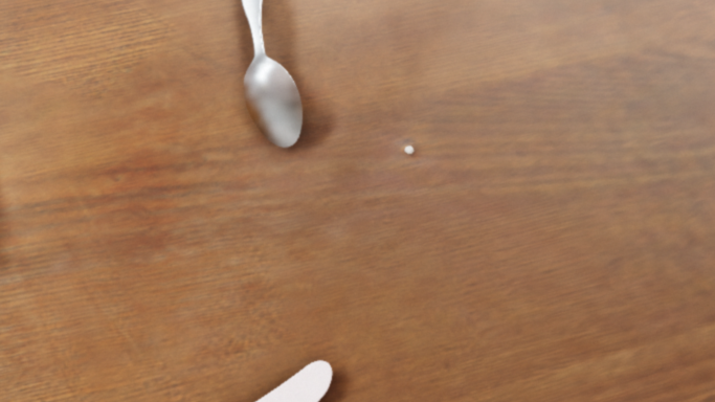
[INFO] camera-to-silver utensil at (277, 108) distance (cm): 46.4
[INFO] point (384, 331) depth (from camera) (cm): 45.5
[INFO] distance from point (384, 331) to the silver utensil at (277, 108) (cm): 11.4
[INFO] depth reading for point (80, 131) (cm): 46.7
[INFO] camera depth of point (512, 370) (cm): 45.5
[INFO] point (217, 345) depth estimate (cm): 44.6
[INFO] point (512, 370) → point (390, 310) length (cm): 6.2
[INFO] point (390, 310) camera distance (cm): 45.7
